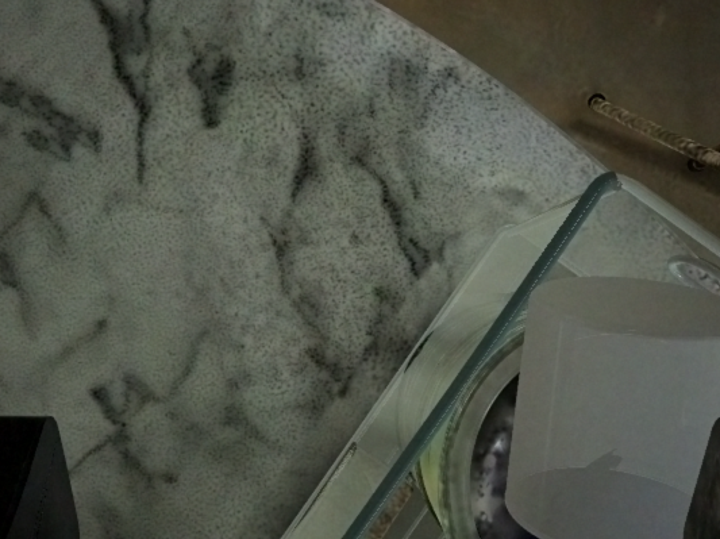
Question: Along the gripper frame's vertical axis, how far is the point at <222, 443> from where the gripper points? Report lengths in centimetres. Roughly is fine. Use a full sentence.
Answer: From the hand camera's perspective, the point at <222, 443> is offset from the gripper centerline by 16 cm down.

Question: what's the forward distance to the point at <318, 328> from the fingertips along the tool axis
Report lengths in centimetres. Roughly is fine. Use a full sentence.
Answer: In the pointing direction, the distance still to close between the jaws and the point at <318, 328> is 20 cm.

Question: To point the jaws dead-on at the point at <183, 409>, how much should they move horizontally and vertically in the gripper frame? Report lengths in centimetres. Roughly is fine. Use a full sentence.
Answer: The alignment correction needed for the point at <183, 409> in the gripper's own frame is 6 cm to the left and 15 cm down.

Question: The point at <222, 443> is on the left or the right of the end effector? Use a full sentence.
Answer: With the gripper as reference, the point at <222, 443> sits to the left.

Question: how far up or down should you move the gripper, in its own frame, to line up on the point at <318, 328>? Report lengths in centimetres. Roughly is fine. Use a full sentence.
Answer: For the arm to point straight at the point at <318, 328>, its up/down shift in the gripper frame is 13 cm down.

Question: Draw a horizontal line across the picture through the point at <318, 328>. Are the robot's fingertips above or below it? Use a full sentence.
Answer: The robot's fingertips appear below the point at <318, 328> in the picture.

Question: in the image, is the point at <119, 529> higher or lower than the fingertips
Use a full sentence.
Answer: The point at <119, 529> is lower in the image.

